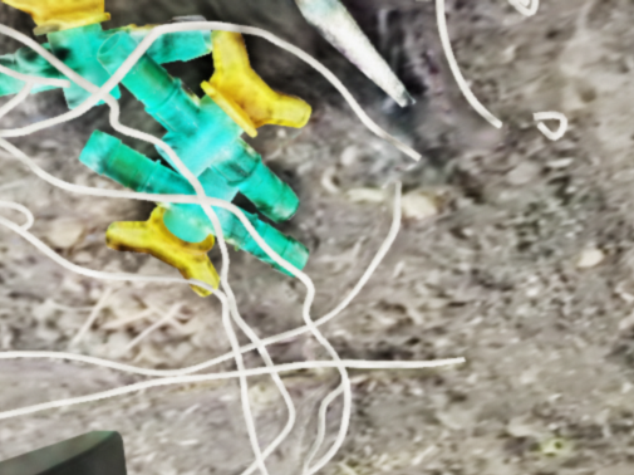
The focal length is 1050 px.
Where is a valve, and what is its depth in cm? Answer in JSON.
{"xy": [217, 136], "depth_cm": 40.0}
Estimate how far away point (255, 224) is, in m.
0.43
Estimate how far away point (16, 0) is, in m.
0.39
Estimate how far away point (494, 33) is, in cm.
39.4
